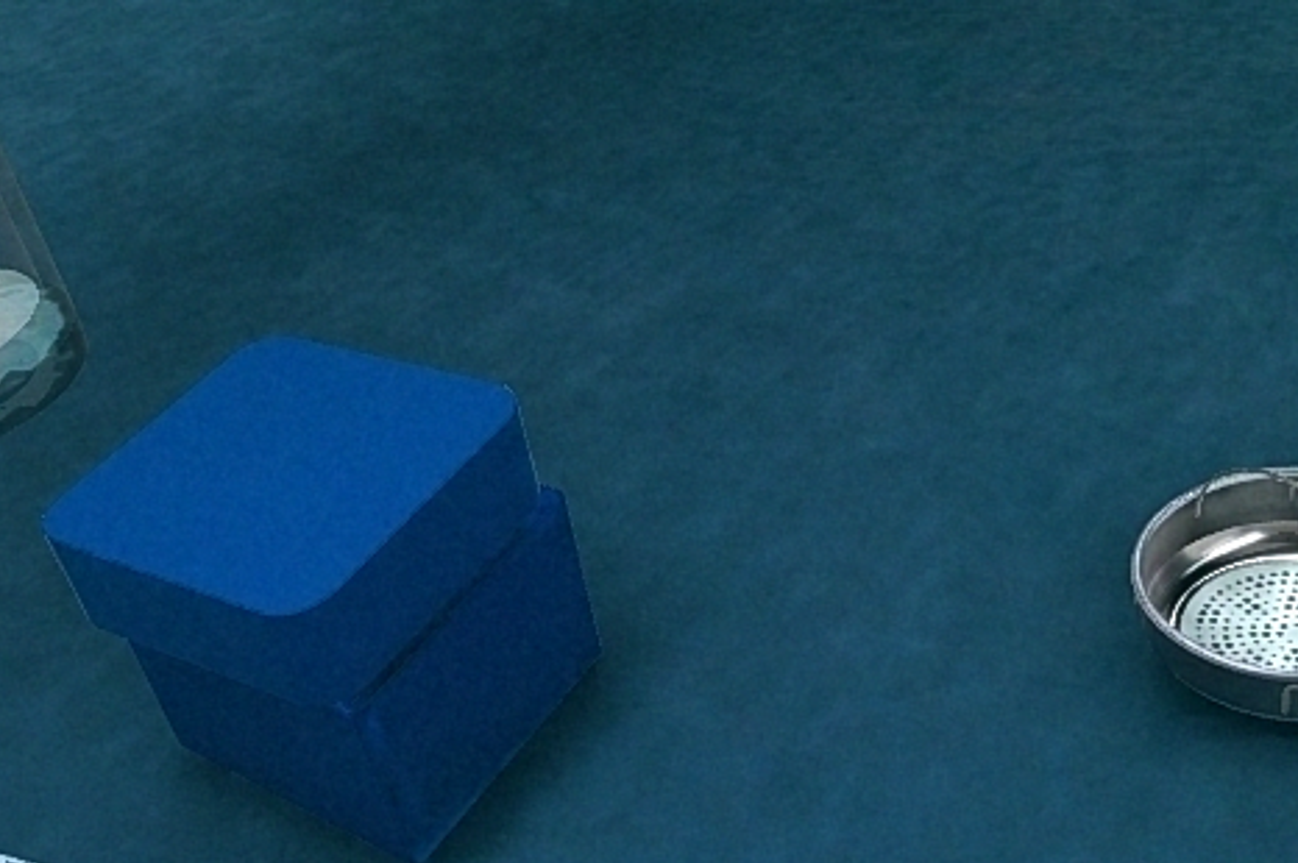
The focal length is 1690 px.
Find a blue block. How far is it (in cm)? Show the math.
Position in the image: (321, 485)
Edge pixels: (195, 385), (508, 762)
Apparent size = √((508 - 195)² + (762 - 385)²) = 490 px
Physical size ≈ 8.5 cm
Depth = focal length × physical size / apparent size = 1690 × 8.5 / 490 = 29.3 cm
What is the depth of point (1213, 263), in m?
0.364
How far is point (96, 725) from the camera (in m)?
0.326
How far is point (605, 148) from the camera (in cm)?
45.9
